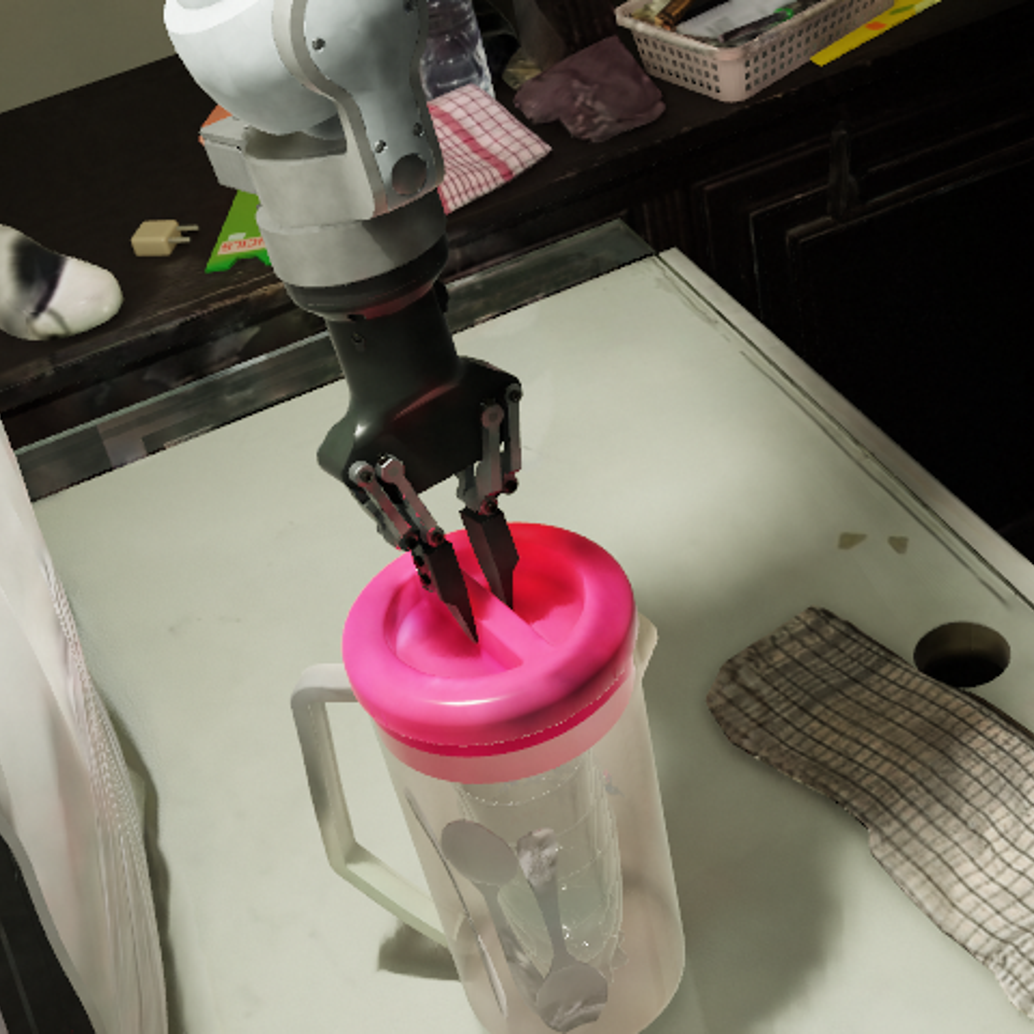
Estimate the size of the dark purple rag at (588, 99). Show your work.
Real size: about 10.4 cm
Opposite edges: (538, 124), (643, 72)
Apparent size = sqrt((643 - 538)^2 + (124 - 72)^2) = 117 px
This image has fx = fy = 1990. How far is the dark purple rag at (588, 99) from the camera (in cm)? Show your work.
Distance from the camera = focal length * real size / apparent size = 1990 * 10.4 / 117 = 176.9 cm
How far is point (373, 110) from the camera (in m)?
0.743
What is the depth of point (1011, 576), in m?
1.287
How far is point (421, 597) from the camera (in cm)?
95.1
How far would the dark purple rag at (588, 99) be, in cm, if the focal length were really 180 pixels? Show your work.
Distance from the camera = focal length * real size / apparent size = 180 * 10.4 / 117 = 16.0 cm
